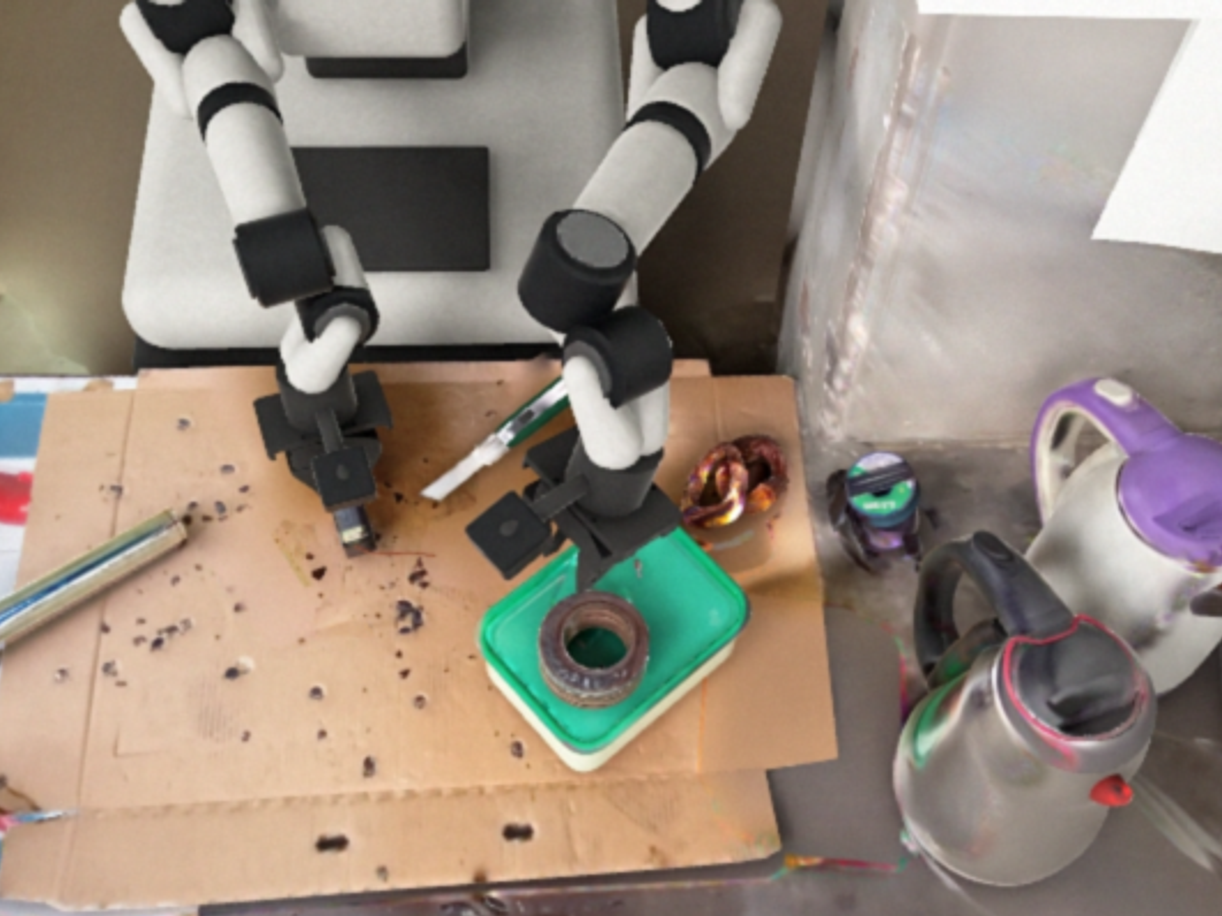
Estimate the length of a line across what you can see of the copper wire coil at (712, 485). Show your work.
Physical size ≈ 5.6 cm
Edge pixels: (686, 485), (747, 485)
Size in the image = 747 − 686 = 61 px
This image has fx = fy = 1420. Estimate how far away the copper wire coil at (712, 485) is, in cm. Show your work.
Depth = focal length × physical size ÷ size in the image = 1420 × 5.6 ÷ 61 = 130.4 cm
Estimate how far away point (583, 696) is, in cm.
106.5
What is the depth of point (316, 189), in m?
1.335
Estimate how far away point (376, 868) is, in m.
1.081
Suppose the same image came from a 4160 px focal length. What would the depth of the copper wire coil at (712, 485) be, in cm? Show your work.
Depth = focal length × physical size ÷ size in the image = 4160 × 5.6 ÷ 61 = 381.9 cm
